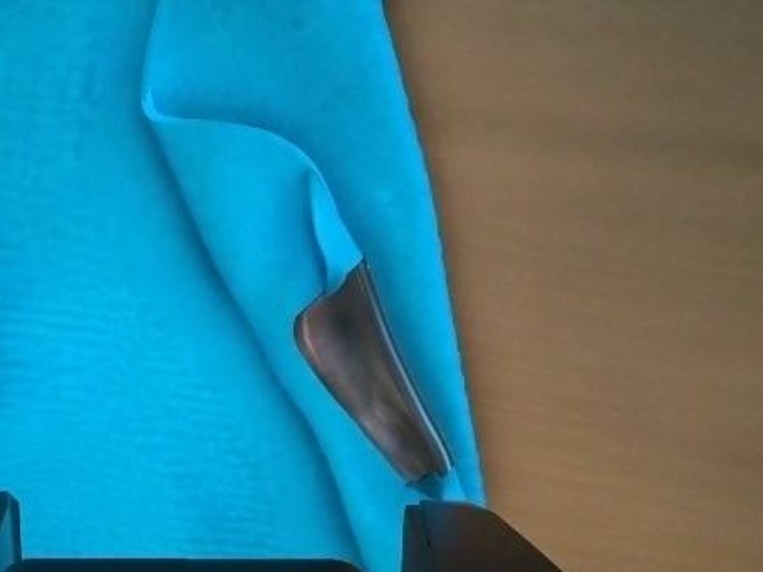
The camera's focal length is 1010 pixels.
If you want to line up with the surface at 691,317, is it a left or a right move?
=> Right
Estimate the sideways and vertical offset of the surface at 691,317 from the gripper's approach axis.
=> 0.092 metres right, 0.013 metres up
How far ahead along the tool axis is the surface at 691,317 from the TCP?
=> Roughly 0.064 metres
